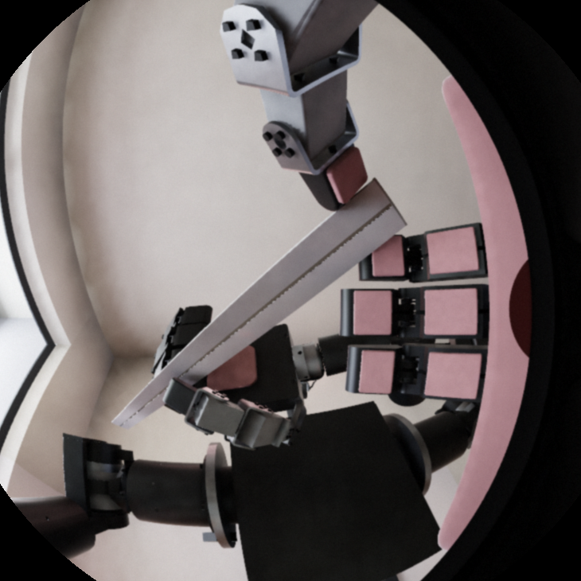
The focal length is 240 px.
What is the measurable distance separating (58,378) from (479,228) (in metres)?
1.75

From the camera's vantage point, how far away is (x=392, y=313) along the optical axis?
0.424 feet

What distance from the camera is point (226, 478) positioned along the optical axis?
0.32 metres

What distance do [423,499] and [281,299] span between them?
418 millimetres

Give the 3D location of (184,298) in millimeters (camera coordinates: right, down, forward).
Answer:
(-713, 52, 1528)

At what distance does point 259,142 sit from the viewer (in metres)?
1.16

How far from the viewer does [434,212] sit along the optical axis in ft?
5.18

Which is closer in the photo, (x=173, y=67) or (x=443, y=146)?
(x=173, y=67)

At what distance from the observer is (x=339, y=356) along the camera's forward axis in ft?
0.89

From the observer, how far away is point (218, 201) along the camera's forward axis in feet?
4.20

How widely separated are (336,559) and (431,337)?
1.159 ft

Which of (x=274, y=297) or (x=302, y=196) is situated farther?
(x=302, y=196)

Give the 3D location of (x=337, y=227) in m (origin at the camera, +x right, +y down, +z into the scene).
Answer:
(0.024, -0.032, 0.120)

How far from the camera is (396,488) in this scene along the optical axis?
0.914 feet

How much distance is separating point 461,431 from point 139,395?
23.49 inches

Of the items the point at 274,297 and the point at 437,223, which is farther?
the point at 437,223

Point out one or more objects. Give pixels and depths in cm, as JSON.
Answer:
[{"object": "long flat strip", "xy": [309, 257], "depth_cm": 13.0}]

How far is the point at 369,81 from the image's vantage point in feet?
3.42
